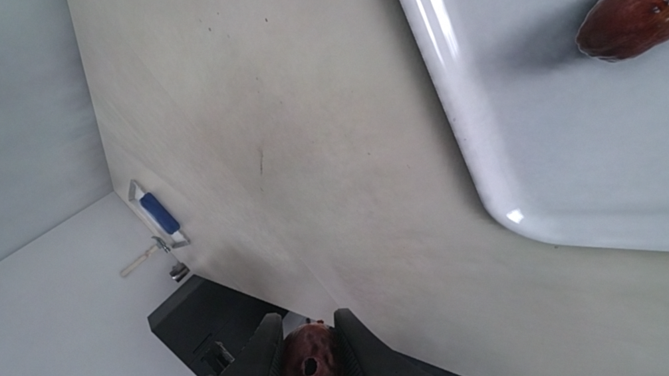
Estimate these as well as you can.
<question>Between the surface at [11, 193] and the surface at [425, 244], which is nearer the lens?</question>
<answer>The surface at [425, 244]</answer>
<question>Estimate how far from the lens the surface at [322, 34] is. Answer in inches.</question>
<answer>7.0 inches</answer>
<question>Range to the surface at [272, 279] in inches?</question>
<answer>23.7 inches</answer>
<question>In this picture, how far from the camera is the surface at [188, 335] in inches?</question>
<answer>52.7 inches</answer>
